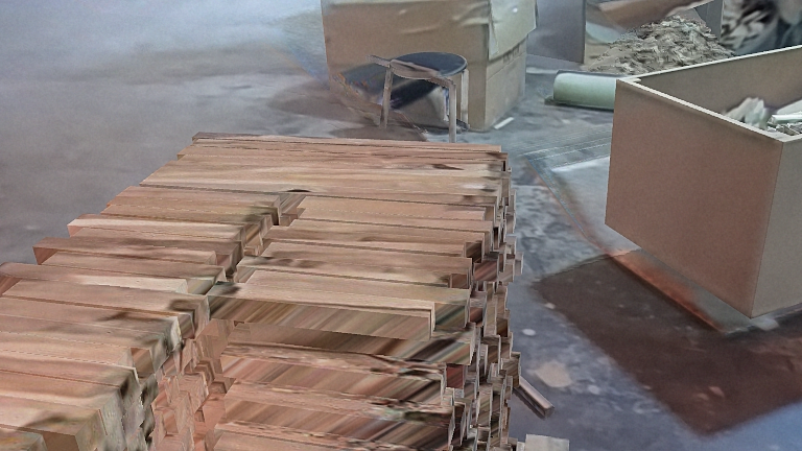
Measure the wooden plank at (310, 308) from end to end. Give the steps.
Physical size ~ 22.5 cm
Edge pixels: (207, 298), (435, 322)
Apparent size = sqrt((435 - 207)**2 + (322 - 298)**2) = 229 px
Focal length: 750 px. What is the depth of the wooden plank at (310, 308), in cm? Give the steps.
Depth = focal length * physical size / apparent size = 750 * 22.5 / 229 = 73.7 cm
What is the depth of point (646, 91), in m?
1.834
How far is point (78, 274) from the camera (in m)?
0.783
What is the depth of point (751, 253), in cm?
162.8
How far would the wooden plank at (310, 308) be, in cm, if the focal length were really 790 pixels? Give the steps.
Depth = focal length * physical size / apparent size = 790 * 22.5 / 229 = 77.6 cm
